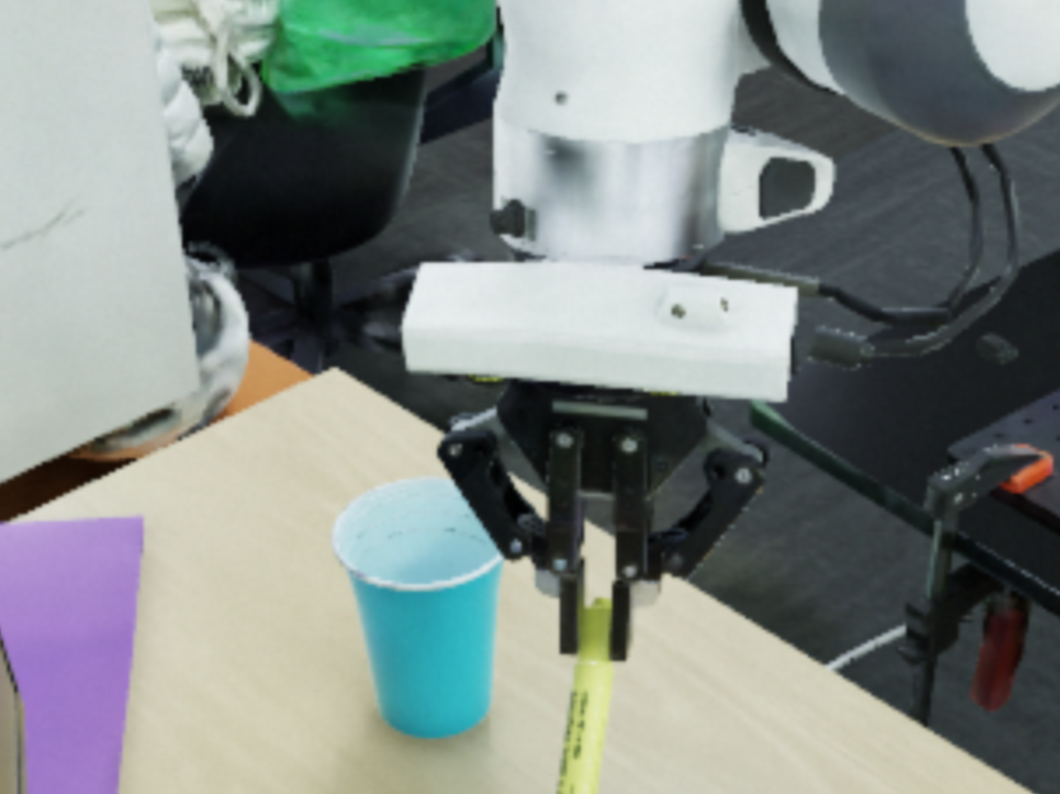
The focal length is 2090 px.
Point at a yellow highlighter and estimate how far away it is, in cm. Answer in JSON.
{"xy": [592, 704], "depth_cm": 86.6}
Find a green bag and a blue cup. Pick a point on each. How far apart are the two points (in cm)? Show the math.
Green bag: at (351, 15), depth: about 240.7 cm
Blue cup: at (425, 543), depth: about 114.1 cm
Difference in the image plane: about 62.1 cm
Depth difference = 240.7 - 114.1 = 126.6 cm
Total distance = sqrt(difference in the image plane^2 + depth difference^2) = sqrt(62.1^2 + 126.6^2) = 141.0 cm
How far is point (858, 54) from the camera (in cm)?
69.7
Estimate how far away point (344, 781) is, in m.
1.112
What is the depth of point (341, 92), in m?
2.513
